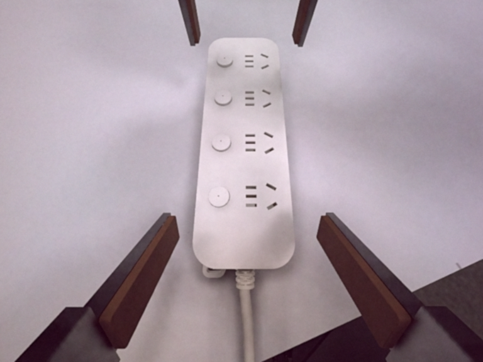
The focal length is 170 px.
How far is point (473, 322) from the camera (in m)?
0.66
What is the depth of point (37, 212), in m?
0.14
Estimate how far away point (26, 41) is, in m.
0.20
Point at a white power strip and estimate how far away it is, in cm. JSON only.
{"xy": [226, 217], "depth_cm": 11.2}
